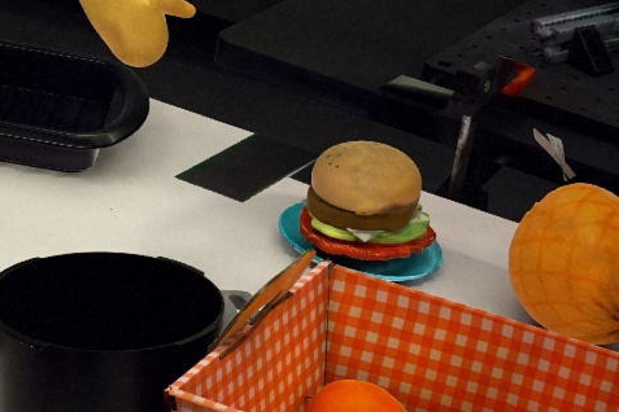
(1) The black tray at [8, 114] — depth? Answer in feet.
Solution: 5.1
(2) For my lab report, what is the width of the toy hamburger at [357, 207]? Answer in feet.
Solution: 0.2
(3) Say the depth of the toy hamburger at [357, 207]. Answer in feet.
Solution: 4.5
